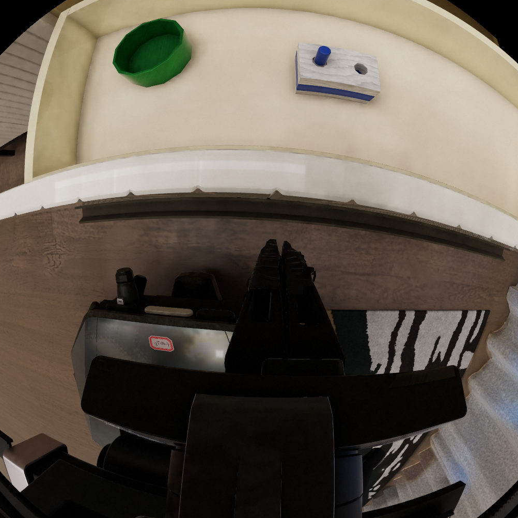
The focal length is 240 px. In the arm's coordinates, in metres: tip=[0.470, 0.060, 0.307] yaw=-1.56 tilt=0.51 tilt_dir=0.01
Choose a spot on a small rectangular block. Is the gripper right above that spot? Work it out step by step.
Small rectangular block: pixel (333, 82)
Where the gripper would land: (267, 213)
Error right in the picture: about 0.037 m
Error up in the picture: about 0.122 m
Picture right, in the arm's axes = (cos(yaw), sin(yaw)) = (cos(-1.56), sin(-1.56)) = (0.011, -1.000)
Picture up, in the arm's axes = (-sin(yaw), cos(yaw)) = (1.000, 0.011)
Move = error right * picture right + error up * picture up = 0.037 * (0.011, -1.000) + 0.122 * (1.000, 0.011) = (0.122, -0.036) m
Target = tip + move = (0.470, 0.060) + (0.122, -0.036) = (0.592, 0.024) m
Distance to move = sqrt(0.122^2 + (-0.036)^2) = 0.127 m
Lined up (within 0.02 m)? 0.127 >= 0.02, so no
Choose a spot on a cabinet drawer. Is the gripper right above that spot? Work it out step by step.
Cabinet drawer: pixel (221, 139)
Where the gripper would land: (267, 213)
Error right in the picture: about -0.044 m
Error up in the picture: about 0.076 m
Picture right, in the arm's axes = (cos(yaw), sin(yaw)) = (cos(-1.56), sin(-1.56)) = (0.011, -1.000)
Picture up, in the arm's axes = (-sin(yaw), cos(yaw)) = (1.000, 0.011)
Move = error right * picture right + error up * picture up = -0.044 * (0.011, -1.000) + 0.076 * (1.000, 0.011) = (0.076, 0.045) m
Target = tip + move = (0.470, 0.060) + (0.076, 0.045) = (0.546, 0.105) m
Distance to move = sqrt(0.076^2 + 0.045^2) = 0.088 m
Lined up (within 0.02 m)? 0.088 >= 0.02, so no
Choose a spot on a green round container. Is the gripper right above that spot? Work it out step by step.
Green round container: pixel (155, 50)
Where the gripper would land: (267, 213)
Error right in the picture: about -0.113 m
Error up in the picture: about 0.178 m
Picture right, in the arm's axes = (cos(yaw), sin(yaw)) = (cos(-1.56), sin(-1.56)) = (0.011, -1.000)
Picture up, in the arm's axes = (-sin(yaw), cos(yaw)) = (1.000, 0.011)
Move = error right * picture right + error up * picture up = -0.113 * (0.011, -1.000) + 0.178 * (1.000, 0.011) = (0.177, 0.115) m
Target = tip + move = (0.470, 0.060) + (0.177, 0.115) = (0.647, 0.175) m
Distance to move = sqrt(0.177^2 + 0.115^2) = 0.211 m
Lined up (within 0.02 m)? 0.211 >= 0.02, so no
